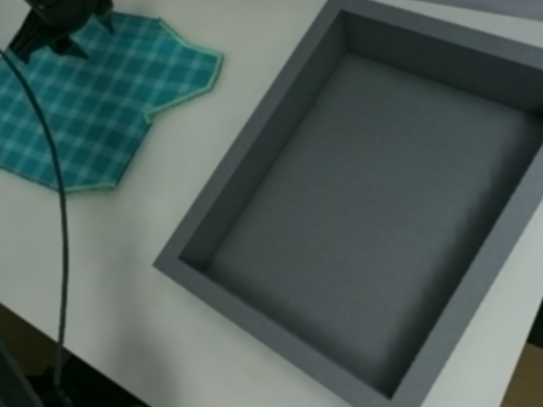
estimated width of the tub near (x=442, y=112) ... 29.3 centimeters.
